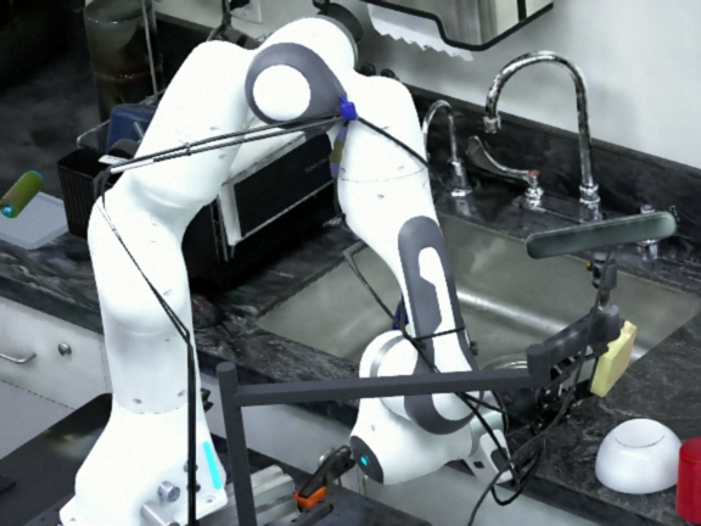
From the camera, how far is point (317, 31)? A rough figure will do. 3.9m
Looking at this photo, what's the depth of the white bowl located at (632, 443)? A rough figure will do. 4.1m
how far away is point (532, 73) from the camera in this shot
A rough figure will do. 4.7m
